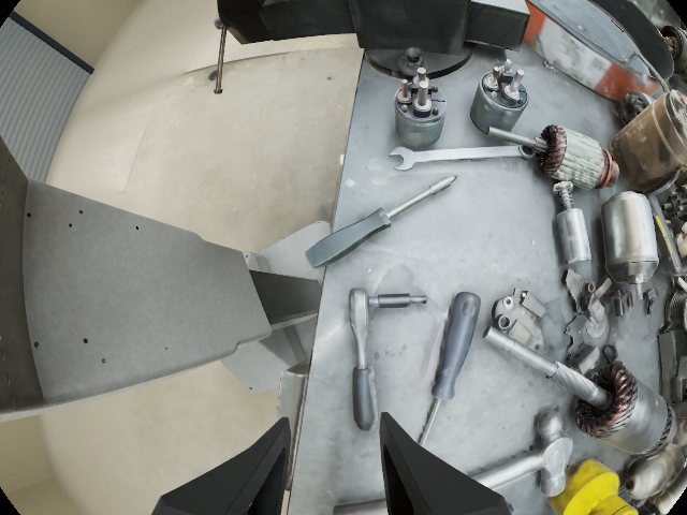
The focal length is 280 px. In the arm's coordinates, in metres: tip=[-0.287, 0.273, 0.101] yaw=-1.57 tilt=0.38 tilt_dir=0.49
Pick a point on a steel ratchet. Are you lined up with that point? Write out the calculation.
Steel ratchet: at (361, 405)
Spot straight below the gripper: (364, 364)
Offset right in the picture: about -0.002 m
Offset up in the picture: about -0.036 m
Picture right, in the arm's axes = (cos(yaw), sin(yaw)) = (cos(-1.57), sin(-1.57)) = (0.001, -1.000)
Picture up, in the arm's axes = (-sin(yaw), cos(yaw)) = (1.000, 0.001)
Move = offset right * picture right + offset up * picture up = -0.002 * (0.001, -1.000) + (-0.036) * (1.000, 0.001) = (-0.036, 0.002) m
Target = tip + move = (-0.287, 0.273) + (-0.036, 0.002) = (-0.323, 0.275) m
Length of the move = sqrt((-0.036)^2 + 0.002^2) = 0.036 m
Lined up (within 0.02 m)? 0.036 >= 0.02, so no
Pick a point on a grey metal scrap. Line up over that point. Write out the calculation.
Grey metal scrap: at (574, 287)
Spot straight below the gripper: (364, 364)
Offset right in the picture: about 0.206 m
Offset up in the picture: about 0.059 m
Picture right, in the arm's axes = (cos(yaw), sin(yaw)) = (cos(-1.57), sin(-1.57)) = (0.001, -1.000)
Picture up, in the arm's axes = (-sin(yaw), cos(yaw)) = (1.000, 0.001)
Move = offset right * picture right + offset up * picture up = 0.206 * (0.001, -1.000) + 0.059 * (1.000, 0.001) = (0.059, -0.206) m
Target = tip + move = (-0.287, 0.273) + (0.059, -0.206) = (-0.228, 0.067) m
Length of the move = sqrt(0.059^2 + (-0.206)^2) = 0.214 m
Lined up to begin with (within 0.02 m)? 0.214 >= 0.02, so no
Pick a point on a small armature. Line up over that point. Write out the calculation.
Small armature: at (574, 158)
Spot straight below the gripper: (364, 364)
Offset right in the picture: about 0.201 m
Offset up in the picture: about 0.174 m
Picture right, in the arm's axes = (cos(yaw), sin(yaw)) = (cos(-1.57), sin(-1.57)) = (0.001, -1.000)
Picture up, in the arm's axes = (-sin(yaw), cos(yaw)) = (1.000, 0.001)
Move = offset right * picture right + offset up * picture up = 0.201 * (0.001, -1.000) + 0.174 * (1.000, 0.001) = (0.174, -0.201) m
Target = tip + move = (-0.287, 0.273) + (0.174, -0.201) = (-0.113, 0.072) m
Length of the move = sqrt(0.174^2 + (-0.201)^2) = 0.266 m
Lined up to begin with (within 0.02 m)? 0.266 >= 0.02, so no
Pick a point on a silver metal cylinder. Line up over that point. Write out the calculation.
Silver metal cylinder: at (637, 267)
Spot straight below the gripper: (364, 364)
Offset right in the picture: about 0.255 m
Offset up in the picture: about 0.072 m
Picture right, in the arm's axes = (cos(yaw), sin(yaw)) = (cos(-1.57), sin(-1.57)) = (0.001, -1.000)
Picture up, in the arm's axes = (-sin(yaw), cos(yaw)) = (1.000, 0.001)
Move = offset right * picture right + offset up * picture up = 0.255 * (0.001, -1.000) + 0.072 * (1.000, 0.001) = (0.072, -0.255) m
Target = tip + move = (-0.287, 0.273) + (0.072, -0.255) = (-0.215, 0.018) m
Length of the move = sqrt(0.072^2 + (-0.255)^2) = 0.265 m
Lined up to begin with (within 0.02 m)? 0.265 >= 0.02, so no
